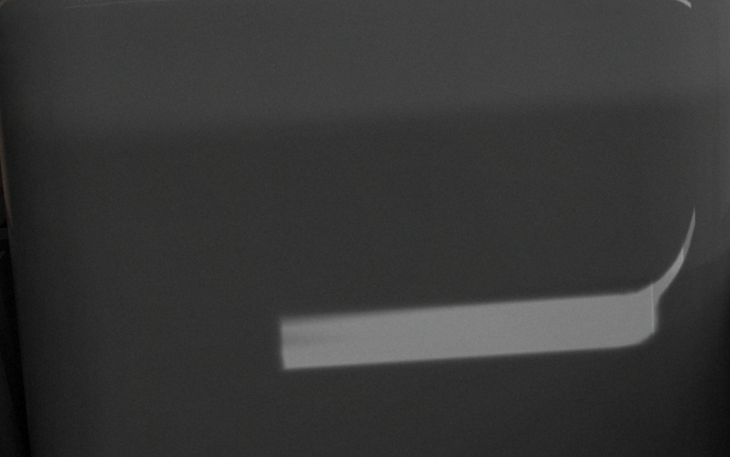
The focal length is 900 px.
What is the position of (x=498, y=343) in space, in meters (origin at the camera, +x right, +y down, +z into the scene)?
(0.008, 0.007, 0.053)

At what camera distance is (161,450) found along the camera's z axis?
0.177ft

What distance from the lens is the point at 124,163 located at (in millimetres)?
52

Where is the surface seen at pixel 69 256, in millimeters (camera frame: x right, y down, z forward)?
(-17, 2, 53)

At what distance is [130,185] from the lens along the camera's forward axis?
5.2 cm

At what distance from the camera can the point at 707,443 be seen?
55 millimetres

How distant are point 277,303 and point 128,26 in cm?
1.8

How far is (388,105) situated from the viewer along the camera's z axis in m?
0.051

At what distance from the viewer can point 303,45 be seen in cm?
5.1

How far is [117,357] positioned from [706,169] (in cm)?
3.6

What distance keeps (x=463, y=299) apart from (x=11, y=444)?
0.030m

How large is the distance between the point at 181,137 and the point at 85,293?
11mm

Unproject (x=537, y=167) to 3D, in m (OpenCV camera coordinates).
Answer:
(0.010, -0.003, 0.052)

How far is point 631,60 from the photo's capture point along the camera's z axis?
0.051 metres

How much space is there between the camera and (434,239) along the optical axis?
0.172 ft

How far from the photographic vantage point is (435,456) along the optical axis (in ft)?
0.177
